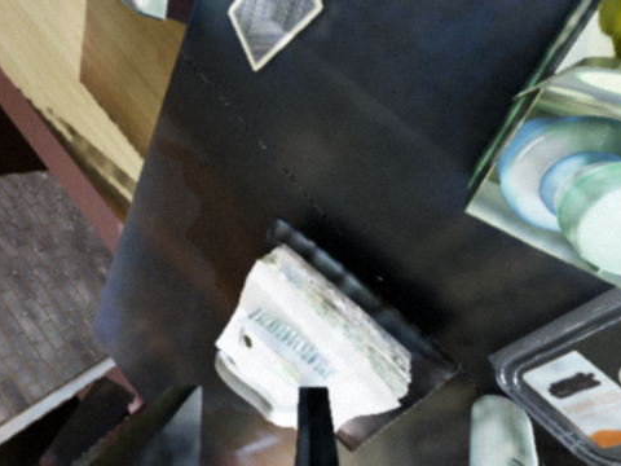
> If I'm looking through this camera, how far away is the spot at (432, 214), in metres? Just the number.
0.247
> distance from camera to the spot at (208, 420), in metres? Just the number.
0.636
> How far does the spot at (140, 251) sit from the spot at (432, 214), in metres? Just the number.
0.523
> Am I right that the spot at (140, 251) is closer to the camera than the spot at (174, 228), or not? Answer yes or no.
no
